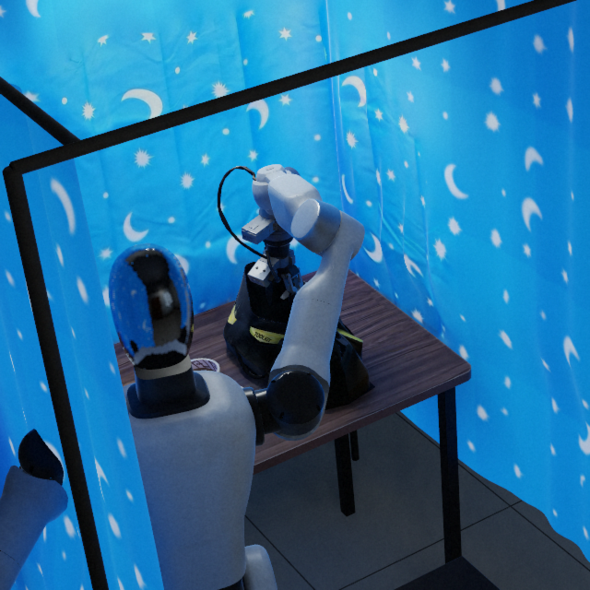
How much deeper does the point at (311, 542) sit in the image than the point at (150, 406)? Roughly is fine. Approximately 1.4 m
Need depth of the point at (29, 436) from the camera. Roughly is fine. Approximately 2.3 m
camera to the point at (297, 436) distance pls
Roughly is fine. Approximately 2.4 m
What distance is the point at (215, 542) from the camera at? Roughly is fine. Approximately 2.4 m
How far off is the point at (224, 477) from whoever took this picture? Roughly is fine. Approximately 2.3 m
